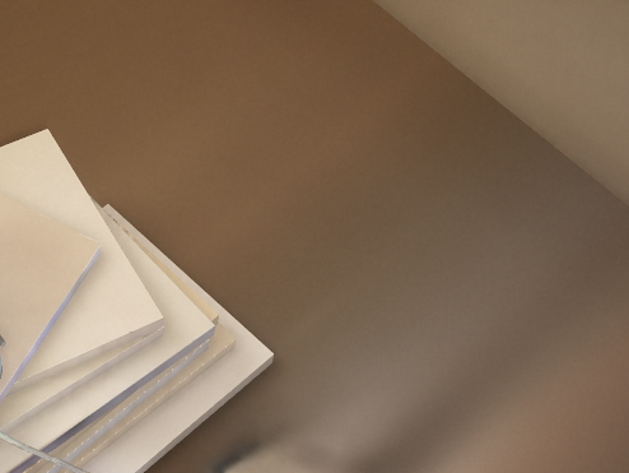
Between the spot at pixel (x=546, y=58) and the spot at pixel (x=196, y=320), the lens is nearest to the spot at pixel (x=196, y=320).
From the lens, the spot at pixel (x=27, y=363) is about 1.70m away.
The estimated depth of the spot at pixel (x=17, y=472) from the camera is 1.69m.
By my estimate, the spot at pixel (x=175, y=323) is 1.79m from the camera.
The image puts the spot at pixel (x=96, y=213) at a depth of 1.80m.
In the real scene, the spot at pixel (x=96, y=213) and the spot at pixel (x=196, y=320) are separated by 0.14m, point to point.
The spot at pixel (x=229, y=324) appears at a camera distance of 1.88m.
